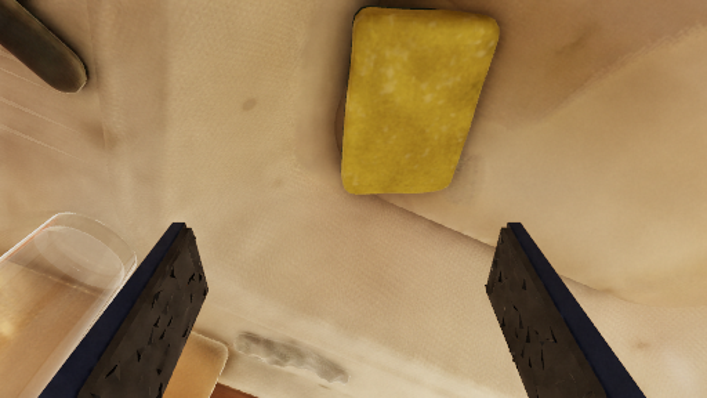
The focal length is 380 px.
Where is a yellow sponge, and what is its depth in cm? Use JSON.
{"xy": [416, 79], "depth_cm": 20.8}
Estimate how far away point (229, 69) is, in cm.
17.4
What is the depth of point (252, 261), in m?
0.258
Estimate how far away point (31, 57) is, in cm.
14.3
